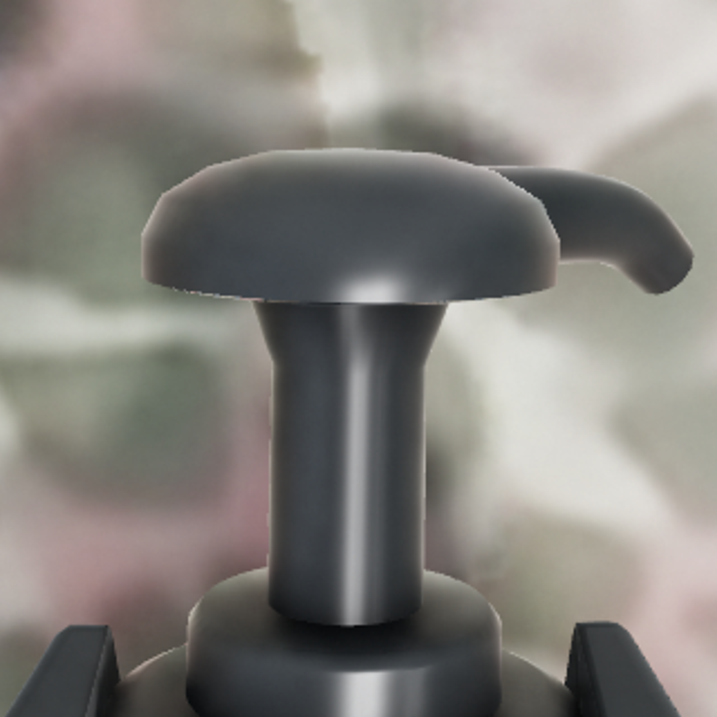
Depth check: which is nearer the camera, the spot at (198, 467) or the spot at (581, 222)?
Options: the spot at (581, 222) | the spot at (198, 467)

the spot at (581, 222)

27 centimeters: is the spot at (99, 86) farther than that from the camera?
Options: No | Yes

No

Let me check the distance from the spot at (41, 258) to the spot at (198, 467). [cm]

2.3 centimeters

